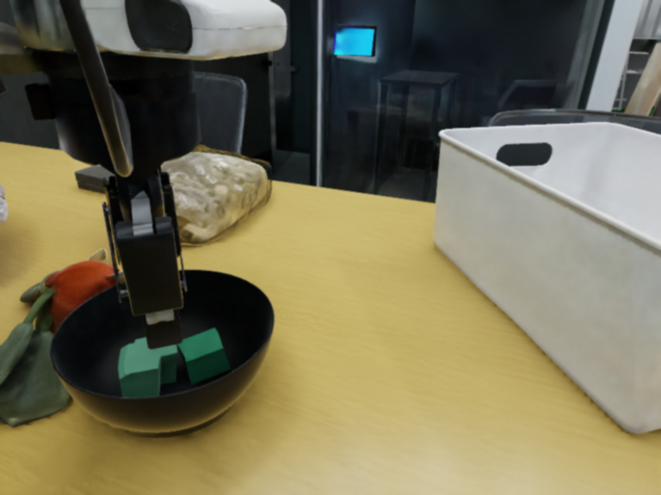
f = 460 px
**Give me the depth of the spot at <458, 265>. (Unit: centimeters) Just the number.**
59

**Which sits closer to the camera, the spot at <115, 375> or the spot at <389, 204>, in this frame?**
spot at <115, 375>

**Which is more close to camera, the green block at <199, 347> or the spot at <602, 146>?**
green block at <199, 347>

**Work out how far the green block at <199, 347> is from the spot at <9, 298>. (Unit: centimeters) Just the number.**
28

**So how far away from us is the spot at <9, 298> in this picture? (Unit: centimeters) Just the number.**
52

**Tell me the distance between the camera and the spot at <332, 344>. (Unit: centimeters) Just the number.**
46

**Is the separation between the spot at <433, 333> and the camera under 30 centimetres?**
Nope

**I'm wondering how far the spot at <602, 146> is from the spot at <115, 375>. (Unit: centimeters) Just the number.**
69

